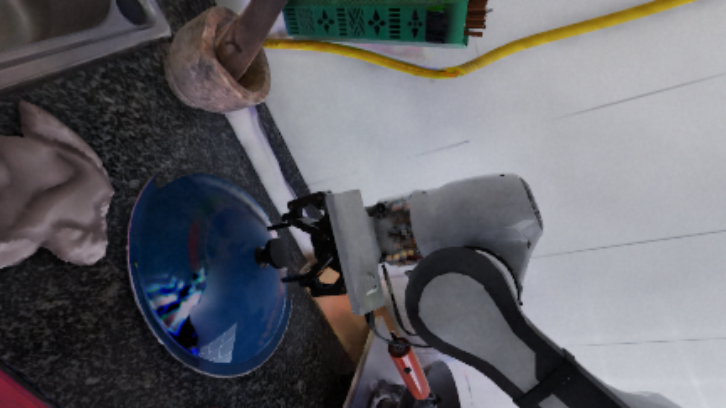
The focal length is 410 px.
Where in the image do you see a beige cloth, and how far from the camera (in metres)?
[7, 178], 0.388 metres

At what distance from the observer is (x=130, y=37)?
57.0 cm

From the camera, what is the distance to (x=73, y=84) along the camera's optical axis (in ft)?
1.615

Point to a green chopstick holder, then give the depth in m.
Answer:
(378,12), 0.569 m

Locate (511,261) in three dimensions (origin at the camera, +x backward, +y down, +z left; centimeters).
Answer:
(-43.1, 6.7, -16.2)

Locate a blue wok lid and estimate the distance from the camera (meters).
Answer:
(190, 235), 0.536 meters

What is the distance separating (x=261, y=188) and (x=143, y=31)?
10.99 inches

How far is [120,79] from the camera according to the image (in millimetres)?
549

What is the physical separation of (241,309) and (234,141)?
0.969ft

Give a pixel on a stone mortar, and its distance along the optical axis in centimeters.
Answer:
(194,62), 56.2 centimeters

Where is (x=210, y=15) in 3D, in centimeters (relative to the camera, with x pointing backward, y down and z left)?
(-56.5, -22.9, 19.1)

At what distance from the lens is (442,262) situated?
0.363 m

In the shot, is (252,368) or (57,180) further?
(252,368)

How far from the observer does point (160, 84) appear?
60.4cm

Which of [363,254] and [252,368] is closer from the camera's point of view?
[363,254]

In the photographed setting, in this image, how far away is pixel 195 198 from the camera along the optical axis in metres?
0.574

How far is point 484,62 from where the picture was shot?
0.554 m

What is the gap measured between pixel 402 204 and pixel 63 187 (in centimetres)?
35.3

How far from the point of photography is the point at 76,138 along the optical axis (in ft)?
1.518

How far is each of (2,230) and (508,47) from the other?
0.575m

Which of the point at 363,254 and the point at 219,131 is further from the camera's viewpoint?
the point at 219,131
